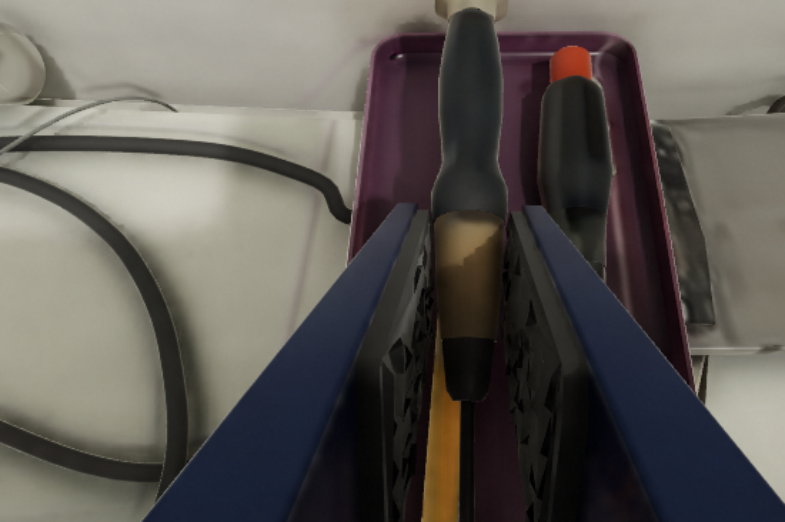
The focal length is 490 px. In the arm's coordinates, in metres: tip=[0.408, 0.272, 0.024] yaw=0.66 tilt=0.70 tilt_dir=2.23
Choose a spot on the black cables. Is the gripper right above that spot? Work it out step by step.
Black cables: at (166, 347)
Where the gripper would land: (466, 309)
Offset right in the picture ≈ -0.074 m
Offset up in the picture ≈ -0.009 m
Picture right, in the arm's axes = (cos(yaw), sin(yaw)) = (cos(0.66), sin(0.66)) = (0.790, 0.613)
Picture up, in the arm's axes = (-sin(yaw), cos(yaw)) = (-0.613, 0.790)
Move = offset right × picture right + offset up × picture up = -0.074 × (0.790, 0.613) + (-0.009) × (-0.613, 0.790) = (-0.053, -0.052) m
New position = tip + move = (0.408, 0.272) + (-0.053, -0.052) = (0.355, 0.220) m
Length of the move = √((-0.053)² + (-0.052)²) = 0.074 m
Lined up (within 0.02 m)? 0.074 ≥ 0.02, so no
